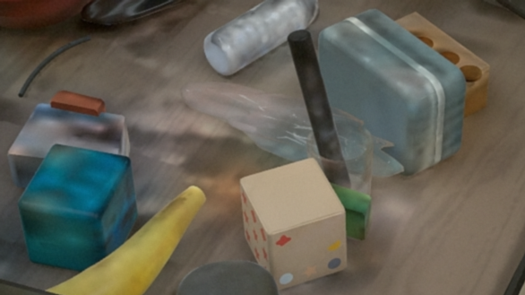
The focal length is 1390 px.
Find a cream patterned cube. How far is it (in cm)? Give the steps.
Location: (291, 204)
Edge pixels: (277, 166), (312, 279)
Size in the image = √((312 - 277)² + (279 - 166)²) = 118 px
Real size ≈ 7.5 cm
Distance = focal length · real size / size in the image = 1390 · 7.5 / 118 = 88.3 cm
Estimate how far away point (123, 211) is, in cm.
89.4
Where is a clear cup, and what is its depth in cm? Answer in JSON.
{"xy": [330, 133], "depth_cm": 90.8}
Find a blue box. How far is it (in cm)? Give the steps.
Location: (57, 220)
Edge pixels: (67, 268), (88, 149)
Size in the image = √((88 - 67)² + (268 - 149)²) = 121 px
Real size ≈ 7.8 cm
Distance = focal length · real size / size in the image = 1390 · 7.8 / 121 = 89.6 cm
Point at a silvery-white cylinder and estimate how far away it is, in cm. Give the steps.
Location: (273, 22)
Edge pixels: (250, 9), (273, 48)
Size in the image = √((273 - 250)² + (48 - 9)²) = 45 px
Real size ≈ 3.3 cm
Distance = focal length · real size / size in the image = 1390 · 3.3 / 45 = 101.9 cm
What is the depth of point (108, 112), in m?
1.010
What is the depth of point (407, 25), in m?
1.023
